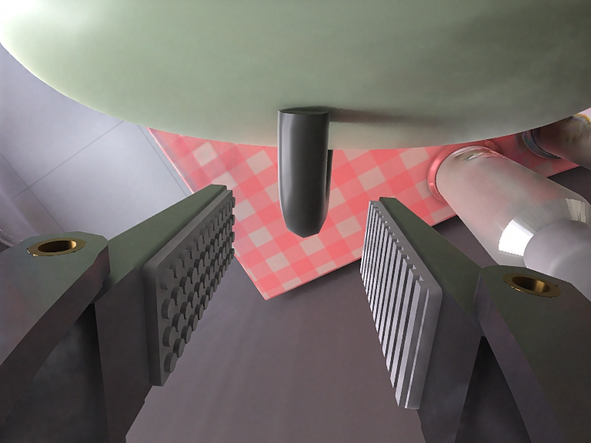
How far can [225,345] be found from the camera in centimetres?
70.5

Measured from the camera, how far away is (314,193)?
0.135 meters

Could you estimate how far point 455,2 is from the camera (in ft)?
0.254

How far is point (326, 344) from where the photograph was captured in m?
0.542

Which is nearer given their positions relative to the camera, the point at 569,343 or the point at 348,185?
the point at 569,343

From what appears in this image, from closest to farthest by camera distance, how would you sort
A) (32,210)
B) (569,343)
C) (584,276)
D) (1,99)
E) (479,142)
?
(569,343) < (584,276) < (479,142) < (1,99) < (32,210)

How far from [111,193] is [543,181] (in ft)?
5.041

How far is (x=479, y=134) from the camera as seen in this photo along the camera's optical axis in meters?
0.170

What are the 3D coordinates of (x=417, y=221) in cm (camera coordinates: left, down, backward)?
(-2.7, 0.0, -8.3)

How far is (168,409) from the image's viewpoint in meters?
0.614

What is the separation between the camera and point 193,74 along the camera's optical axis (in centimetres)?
10.6

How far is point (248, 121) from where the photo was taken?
14.6 cm

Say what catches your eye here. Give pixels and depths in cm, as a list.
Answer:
- cylindrical container (488,205): 38.5 cm

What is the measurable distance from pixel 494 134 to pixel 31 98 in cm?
171.7

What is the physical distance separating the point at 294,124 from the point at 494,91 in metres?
0.062

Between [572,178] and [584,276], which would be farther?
[572,178]

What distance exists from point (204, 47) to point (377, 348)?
45.6 centimetres

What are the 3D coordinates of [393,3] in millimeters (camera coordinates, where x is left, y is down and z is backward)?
(-21, -46, -77)
